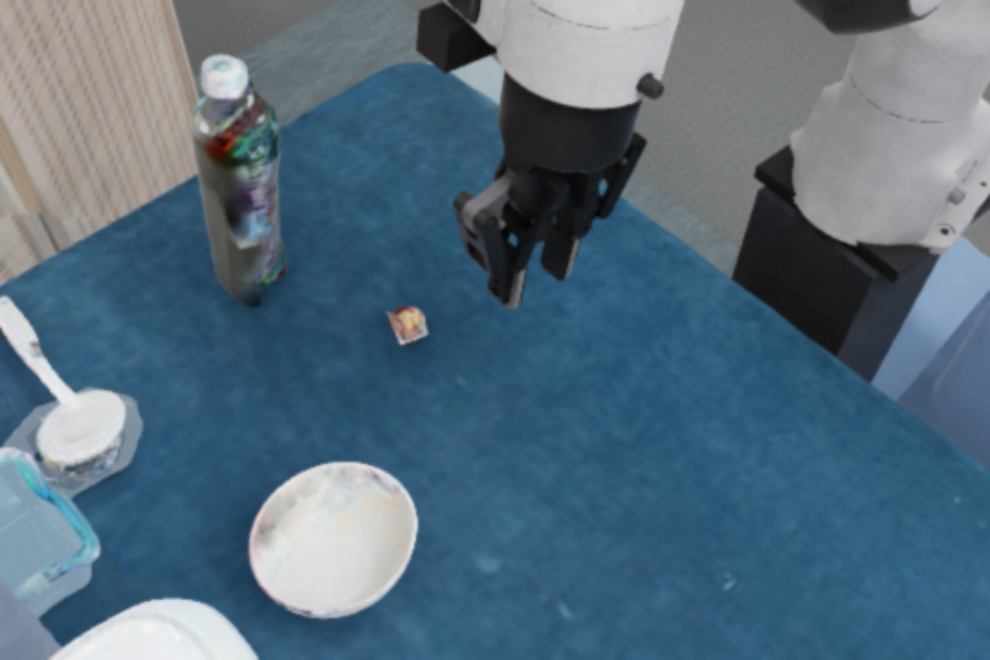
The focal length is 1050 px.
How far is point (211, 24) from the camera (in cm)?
232.0
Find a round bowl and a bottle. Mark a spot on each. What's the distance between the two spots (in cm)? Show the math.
Round bowl: pixel (369, 543), depth ≈ 77.1 cm
Bottle: pixel (242, 156), depth ≈ 78.2 cm
Difference in the image plane ≈ 30.2 cm
Depth difference = 78.2 - 77.1 = 1.1 cm
Total distance = √(difference in the image plane² + depth difference²) = √(30.2² + 1.1²) = 30.2 cm
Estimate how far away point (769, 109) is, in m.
2.19
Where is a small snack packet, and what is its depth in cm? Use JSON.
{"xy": [413, 329], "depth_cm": 88.3}
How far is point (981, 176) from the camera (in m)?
1.00
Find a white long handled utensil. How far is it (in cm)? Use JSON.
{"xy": [76, 426], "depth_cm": 79.3}
